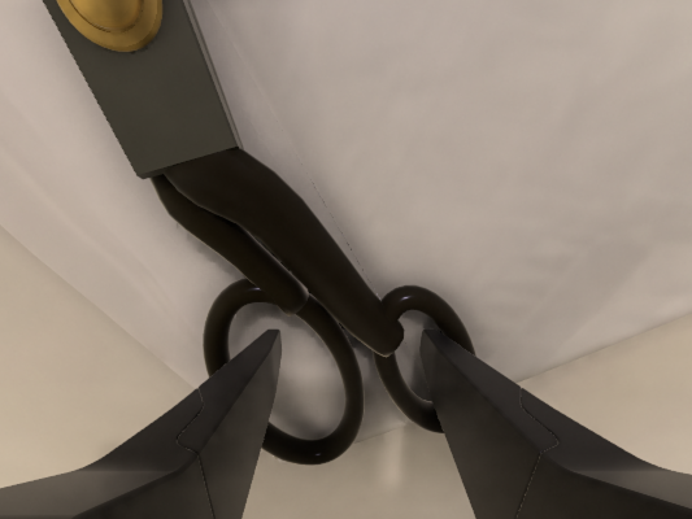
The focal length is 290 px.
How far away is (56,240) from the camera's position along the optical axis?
8.6 cm

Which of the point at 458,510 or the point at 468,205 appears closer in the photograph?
the point at 468,205

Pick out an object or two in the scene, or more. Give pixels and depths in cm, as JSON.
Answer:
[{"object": "black large scissors", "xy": [153, 97], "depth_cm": 5.8}]

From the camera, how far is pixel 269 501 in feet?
0.478

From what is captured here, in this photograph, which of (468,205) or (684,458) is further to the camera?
(684,458)

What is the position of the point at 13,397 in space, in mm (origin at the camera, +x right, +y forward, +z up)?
(-135, 113, -56)

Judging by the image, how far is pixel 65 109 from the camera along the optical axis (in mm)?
72

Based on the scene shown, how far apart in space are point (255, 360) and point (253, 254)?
28 millimetres

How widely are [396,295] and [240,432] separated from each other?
2.13 inches

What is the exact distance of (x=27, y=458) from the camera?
0.126m

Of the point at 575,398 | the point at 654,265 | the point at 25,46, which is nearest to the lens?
the point at 25,46

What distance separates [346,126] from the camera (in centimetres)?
7.7

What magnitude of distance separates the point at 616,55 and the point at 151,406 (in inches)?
7.47

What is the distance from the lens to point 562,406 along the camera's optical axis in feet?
0.421

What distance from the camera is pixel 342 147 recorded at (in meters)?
0.079

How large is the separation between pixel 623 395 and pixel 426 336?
0.328 feet

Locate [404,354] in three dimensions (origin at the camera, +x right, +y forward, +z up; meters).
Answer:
(0.021, 0.108, -0.035)

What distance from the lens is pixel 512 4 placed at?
2.73 inches
